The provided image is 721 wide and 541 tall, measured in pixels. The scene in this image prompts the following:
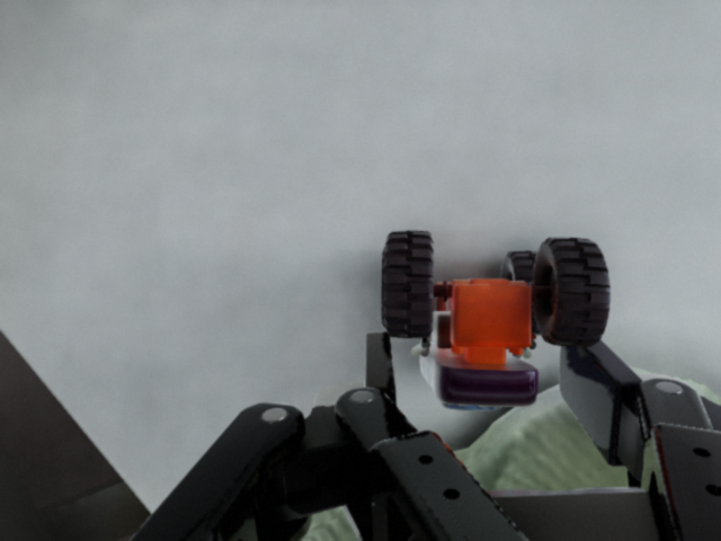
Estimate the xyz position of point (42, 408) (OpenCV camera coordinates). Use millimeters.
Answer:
(-588, 255, 1019)

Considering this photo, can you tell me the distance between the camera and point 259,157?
0.185 meters

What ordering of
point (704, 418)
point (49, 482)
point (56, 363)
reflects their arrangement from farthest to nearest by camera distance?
1. point (49, 482)
2. point (56, 363)
3. point (704, 418)

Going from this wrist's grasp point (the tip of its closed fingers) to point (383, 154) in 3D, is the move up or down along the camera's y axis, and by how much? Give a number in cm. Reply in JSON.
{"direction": "up", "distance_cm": 6.4}

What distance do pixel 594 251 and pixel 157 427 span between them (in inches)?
6.46

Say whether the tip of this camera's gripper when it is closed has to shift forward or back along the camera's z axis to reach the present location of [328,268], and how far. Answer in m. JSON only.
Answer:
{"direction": "forward", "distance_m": 0.027}

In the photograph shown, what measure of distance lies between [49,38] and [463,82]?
135 millimetres

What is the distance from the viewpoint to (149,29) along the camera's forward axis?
17.8cm

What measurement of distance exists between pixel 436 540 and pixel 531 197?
13.7 centimetres

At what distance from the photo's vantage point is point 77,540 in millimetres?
874

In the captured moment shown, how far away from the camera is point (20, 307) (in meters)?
0.198

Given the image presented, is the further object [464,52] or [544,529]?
[464,52]

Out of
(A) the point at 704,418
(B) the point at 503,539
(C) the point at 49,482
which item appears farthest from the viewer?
(C) the point at 49,482

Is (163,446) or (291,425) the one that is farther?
(163,446)

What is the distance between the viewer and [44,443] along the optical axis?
103.4cm

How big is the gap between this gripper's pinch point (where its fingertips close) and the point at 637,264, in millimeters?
72

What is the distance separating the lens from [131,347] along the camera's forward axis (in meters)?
0.200

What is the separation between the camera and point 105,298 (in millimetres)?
196

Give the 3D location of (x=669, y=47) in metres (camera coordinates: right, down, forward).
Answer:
(0.099, -0.071, 0.176)

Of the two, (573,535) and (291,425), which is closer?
(573,535)

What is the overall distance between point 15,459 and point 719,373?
1.194 m

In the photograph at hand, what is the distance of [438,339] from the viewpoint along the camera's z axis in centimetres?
15.0

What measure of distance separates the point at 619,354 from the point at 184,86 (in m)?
0.176

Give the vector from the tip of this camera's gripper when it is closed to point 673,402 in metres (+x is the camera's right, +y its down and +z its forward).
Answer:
(0.029, 0.001, -0.056)

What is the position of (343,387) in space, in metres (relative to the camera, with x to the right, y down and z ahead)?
(-0.004, 0.028, 0.134)

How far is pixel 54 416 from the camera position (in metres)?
1.022
